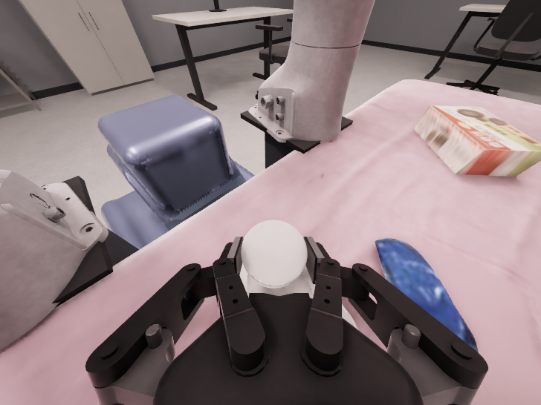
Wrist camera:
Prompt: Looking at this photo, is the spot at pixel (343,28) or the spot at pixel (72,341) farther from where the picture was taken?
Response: spot at pixel (343,28)

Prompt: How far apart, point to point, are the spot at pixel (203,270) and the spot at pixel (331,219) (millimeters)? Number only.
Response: 182

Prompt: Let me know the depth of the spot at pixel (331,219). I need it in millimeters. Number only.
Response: 237

